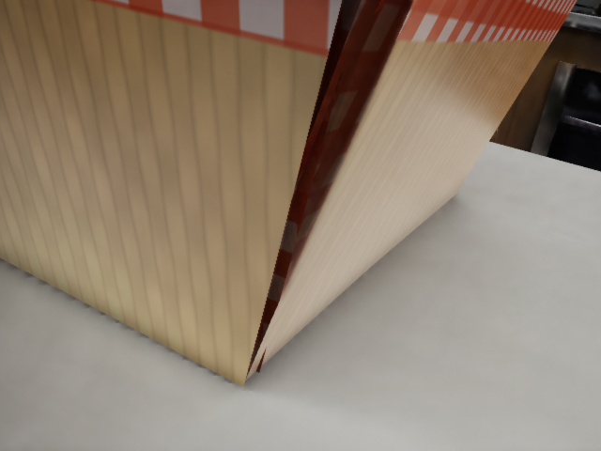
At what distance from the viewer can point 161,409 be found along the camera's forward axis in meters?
0.088

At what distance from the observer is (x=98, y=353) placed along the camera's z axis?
0.319 feet

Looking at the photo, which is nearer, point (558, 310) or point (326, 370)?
point (326, 370)

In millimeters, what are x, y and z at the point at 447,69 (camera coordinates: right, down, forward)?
(21, -22, 83)

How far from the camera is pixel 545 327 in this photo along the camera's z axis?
131mm

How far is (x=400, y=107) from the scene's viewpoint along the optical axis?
73mm

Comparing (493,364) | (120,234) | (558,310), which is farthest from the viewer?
(558,310)

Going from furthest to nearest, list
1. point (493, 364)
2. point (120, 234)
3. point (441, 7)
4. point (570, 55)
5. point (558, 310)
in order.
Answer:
point (570, 55) → point (558, 310) → point (493, 364) → point (120, 234) → point (441, 7)

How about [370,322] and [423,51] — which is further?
[370,322]

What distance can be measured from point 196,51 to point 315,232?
26mm

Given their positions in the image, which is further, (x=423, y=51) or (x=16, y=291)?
(x=16, y=291)

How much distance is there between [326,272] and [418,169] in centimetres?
3.4

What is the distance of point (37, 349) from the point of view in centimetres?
9.6

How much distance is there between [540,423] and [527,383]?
1.1 cm

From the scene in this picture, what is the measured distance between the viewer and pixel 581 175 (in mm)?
276

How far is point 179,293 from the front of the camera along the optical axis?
0.297ft

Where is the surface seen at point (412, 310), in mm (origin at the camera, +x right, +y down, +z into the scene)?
(25, 19, 128)

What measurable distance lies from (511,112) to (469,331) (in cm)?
187.3

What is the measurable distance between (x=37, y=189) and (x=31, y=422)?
3.8 cm

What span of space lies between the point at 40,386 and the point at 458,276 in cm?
10.0

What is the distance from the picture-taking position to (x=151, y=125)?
7.5 centimetres

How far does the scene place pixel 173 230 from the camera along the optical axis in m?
0.083

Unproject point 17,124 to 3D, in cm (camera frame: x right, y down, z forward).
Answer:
(-4.4, -1.6, 9.2)
